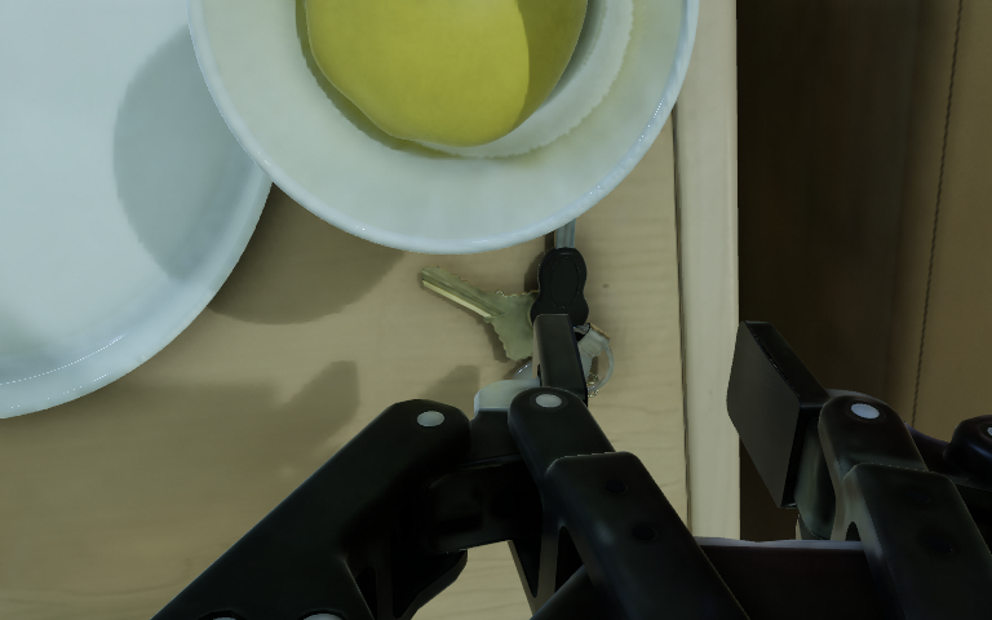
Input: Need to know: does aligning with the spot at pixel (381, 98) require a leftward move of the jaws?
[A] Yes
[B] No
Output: [A]
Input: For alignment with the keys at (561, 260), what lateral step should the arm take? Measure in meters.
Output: 0.013 meters to the left.
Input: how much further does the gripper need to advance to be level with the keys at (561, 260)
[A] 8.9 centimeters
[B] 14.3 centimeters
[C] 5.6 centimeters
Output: [A]
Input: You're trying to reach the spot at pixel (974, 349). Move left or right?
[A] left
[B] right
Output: [B]
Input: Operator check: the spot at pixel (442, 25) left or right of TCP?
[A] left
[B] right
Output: [A]
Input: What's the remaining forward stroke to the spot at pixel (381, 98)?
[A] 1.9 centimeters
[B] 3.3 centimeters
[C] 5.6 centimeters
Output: [B]
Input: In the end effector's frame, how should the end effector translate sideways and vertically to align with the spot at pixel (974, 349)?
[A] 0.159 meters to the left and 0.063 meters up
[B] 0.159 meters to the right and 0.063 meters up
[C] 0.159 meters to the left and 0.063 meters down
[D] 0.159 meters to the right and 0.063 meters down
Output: [D]
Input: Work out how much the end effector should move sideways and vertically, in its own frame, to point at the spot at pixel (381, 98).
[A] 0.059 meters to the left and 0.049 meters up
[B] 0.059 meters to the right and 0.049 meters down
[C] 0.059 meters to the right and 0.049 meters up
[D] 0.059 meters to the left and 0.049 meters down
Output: [A]
